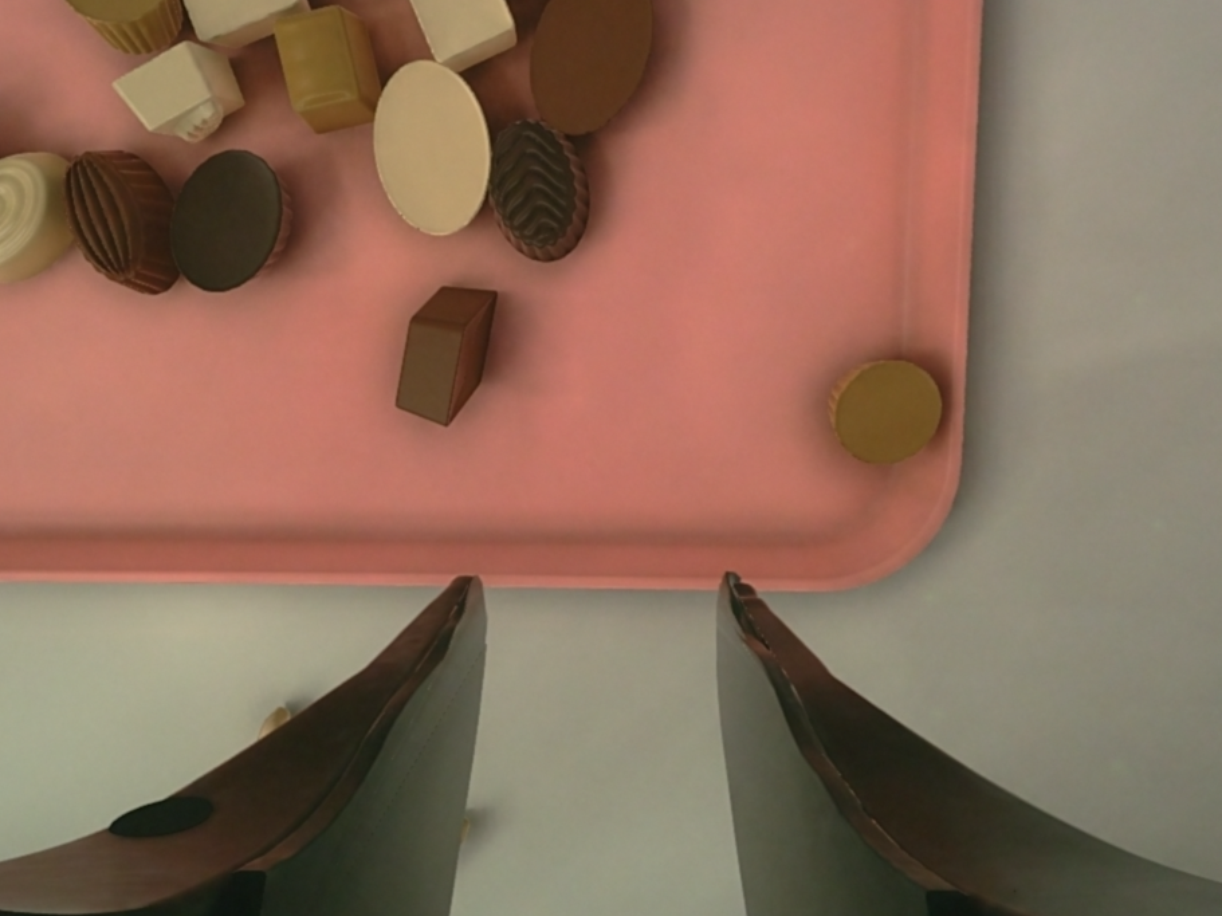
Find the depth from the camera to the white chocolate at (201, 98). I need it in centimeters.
approx. 21.1 cm
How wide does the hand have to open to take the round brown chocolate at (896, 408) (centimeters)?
approx. 2.7 cm
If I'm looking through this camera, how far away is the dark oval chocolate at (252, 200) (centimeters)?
approx. 21.9 cm
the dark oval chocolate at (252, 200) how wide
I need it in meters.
approx. 0.035 m
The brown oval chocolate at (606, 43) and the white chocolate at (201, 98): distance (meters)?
approx. 0.098 m
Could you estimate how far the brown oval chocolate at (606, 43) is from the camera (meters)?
approx. 0.212 m
